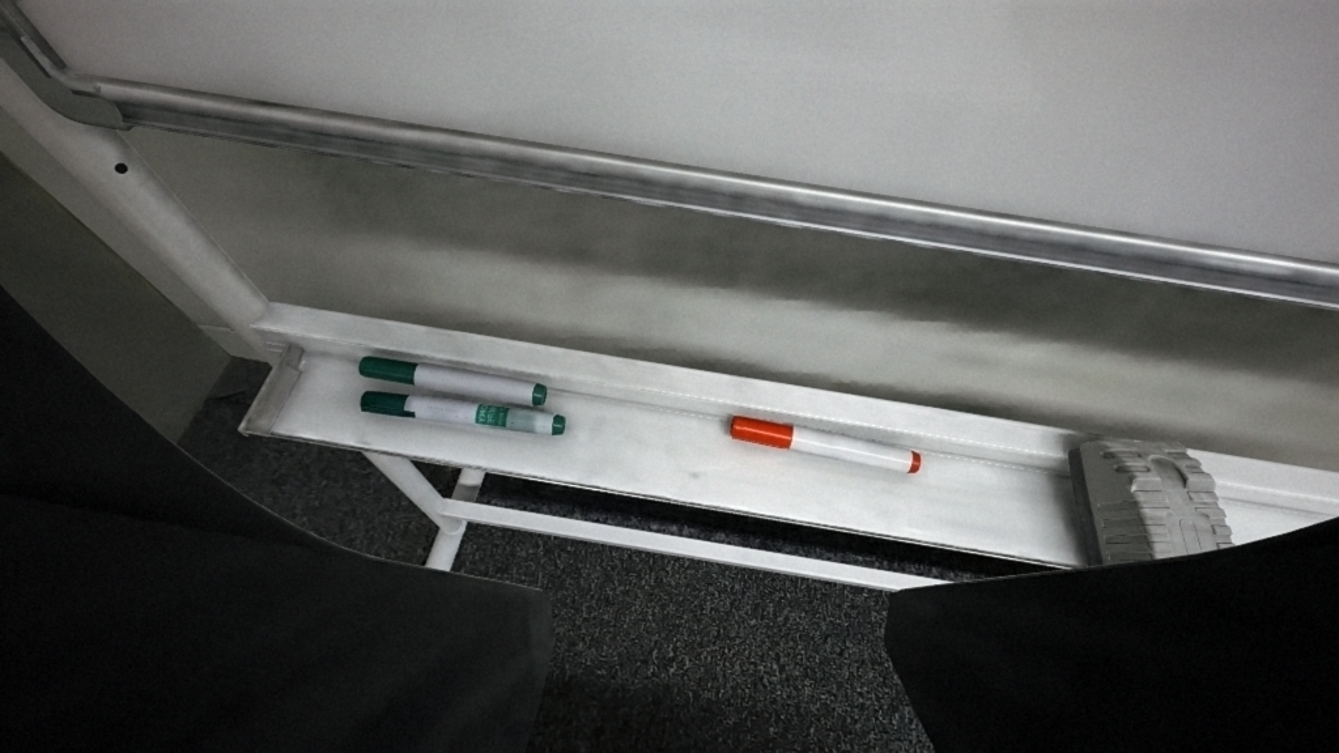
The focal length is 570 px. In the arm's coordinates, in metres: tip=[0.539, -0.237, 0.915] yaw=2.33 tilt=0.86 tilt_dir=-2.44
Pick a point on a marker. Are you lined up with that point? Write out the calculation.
Marker: pixel (552, 421)
Going straight down, the gripper lands at: (640, 697)
Gap right in the picture ≈ -0.076 m
Gap up in the picture ≈ 0.161 m
Picture right, in the arm's axes = (cos(yaw), sin(yaw)) = (cos(2.33), sin(2.33)) = (-0.688, 0.725)
Picture up, in the arm's axes = (-sin(yaw), cos(yaw)) = (-0.725, -0.688)
Move = gap right · picture right + gap up · picture up = -0.076 · (-0.688, 0.725) + 0.161 · (-0.725, -0.688) = (-0.064, -0.166) m
Goal = tip + move = (0.539, -0.237) + (-0.064, -0.166) = (0.475, -0.403) m
Length of the move = √((-0.064)² + (-0.166)²) = 0.178 m
Lined up (within 0.02 m)? 0.178 ≥ 0.02, so no
